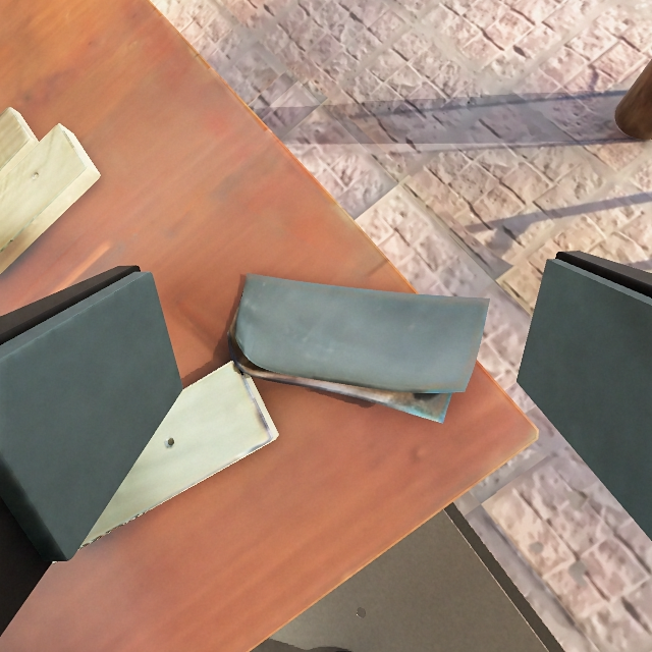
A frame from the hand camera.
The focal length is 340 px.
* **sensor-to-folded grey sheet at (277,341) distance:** 17cm
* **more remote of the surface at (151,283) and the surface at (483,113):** The surface at (483,113)
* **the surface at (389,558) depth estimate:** 46cm
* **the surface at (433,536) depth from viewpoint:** 45cm
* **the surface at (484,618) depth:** 43cm
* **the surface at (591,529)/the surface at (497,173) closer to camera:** The surface at (591,529)
